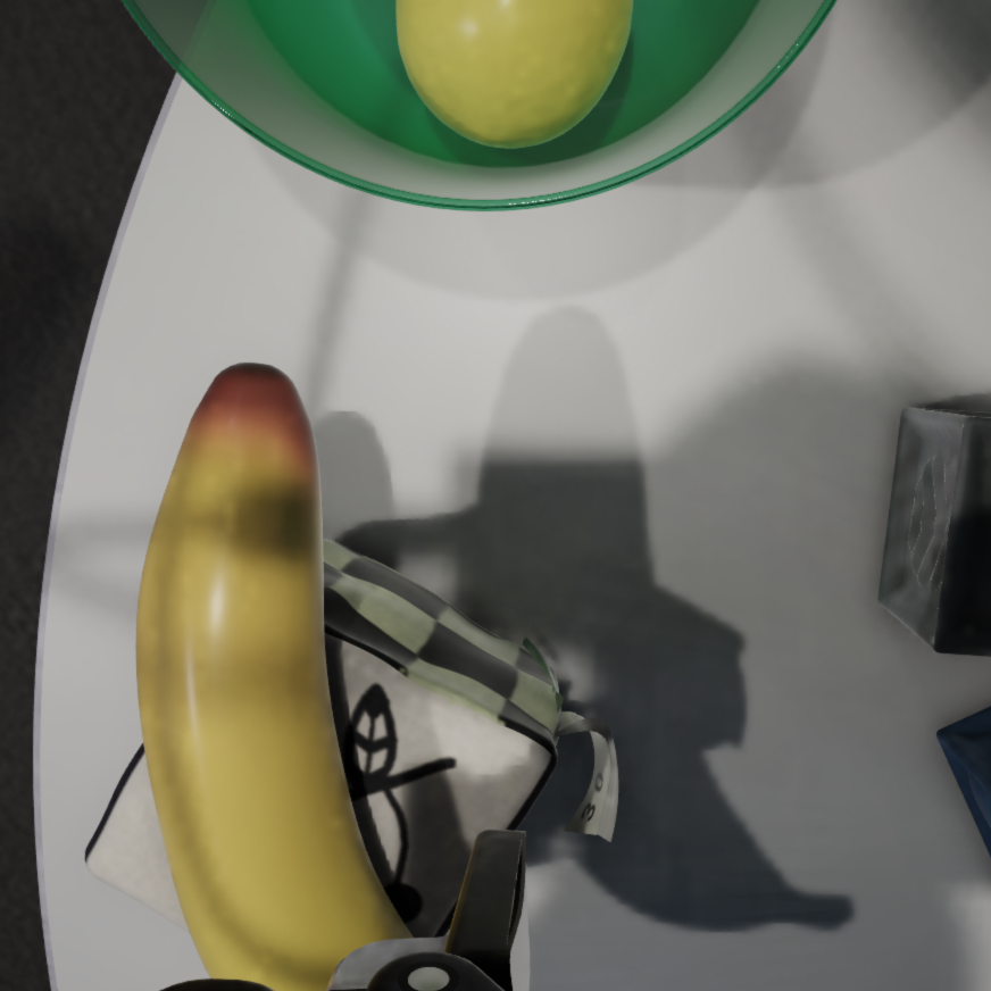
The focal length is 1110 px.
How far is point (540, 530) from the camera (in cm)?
30.5
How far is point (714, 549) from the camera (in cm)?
30.6
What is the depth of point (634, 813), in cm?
32.0
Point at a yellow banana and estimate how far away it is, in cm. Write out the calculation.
Location: (239, 807)
Opposite edges: (140, 713), (327, 677)
Size in pixels = √((327 − 140)² + (713 − 677)²) = 190 px
Actual size ≈ 3.5 cm
Distance = focal length × actual size ÷ size in pixels = 1110 × 3.5 ÷ 190 = 20.4 cm
